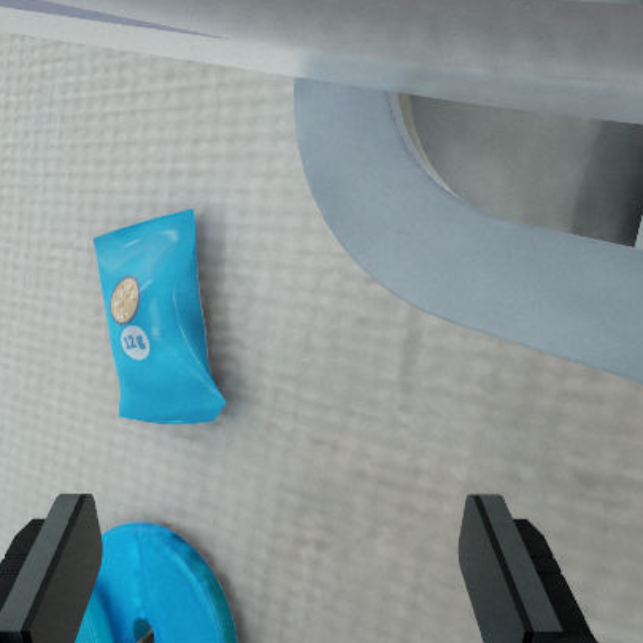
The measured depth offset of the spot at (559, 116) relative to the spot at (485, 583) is 23 millimetres.
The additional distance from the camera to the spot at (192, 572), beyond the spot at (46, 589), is 176 millimetres.
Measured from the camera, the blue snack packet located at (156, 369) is 282 millimetres away.
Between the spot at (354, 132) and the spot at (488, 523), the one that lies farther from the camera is the spot at (488, 523).
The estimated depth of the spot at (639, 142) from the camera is 195 millimetres.
